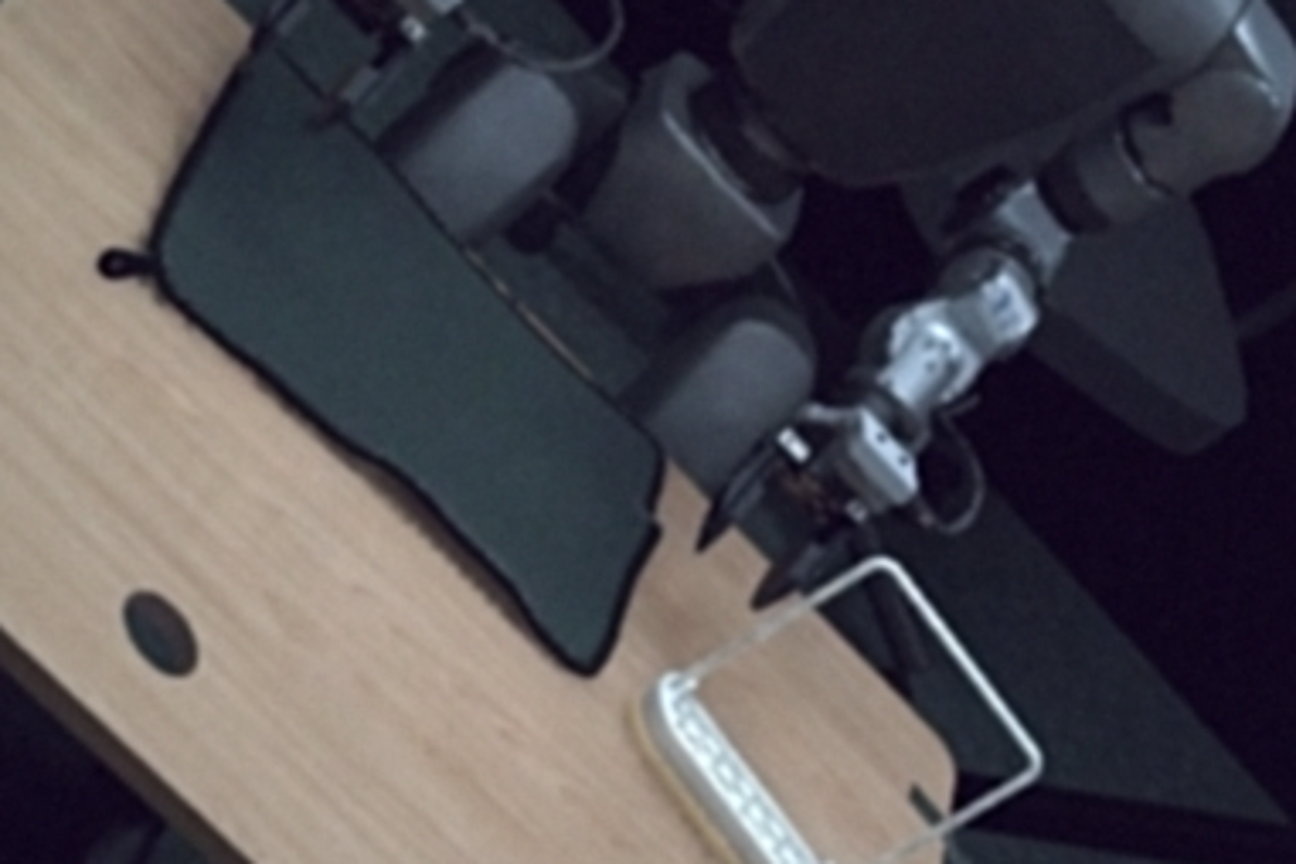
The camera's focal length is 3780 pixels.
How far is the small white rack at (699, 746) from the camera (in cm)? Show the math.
True size ~ 18.8 cm
Edges: (697, 826), (965, 653)
Size in pixels = sqrt((965 - 697)**2 + (826 - 653)**2) = 319 px
Distance from the camera = focal length * true size / size in pixels = 3780 * 18.8 / 319 = 222.8 cm
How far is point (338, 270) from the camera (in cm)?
218.6
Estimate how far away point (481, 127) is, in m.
2.380
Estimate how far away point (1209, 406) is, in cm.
362.2
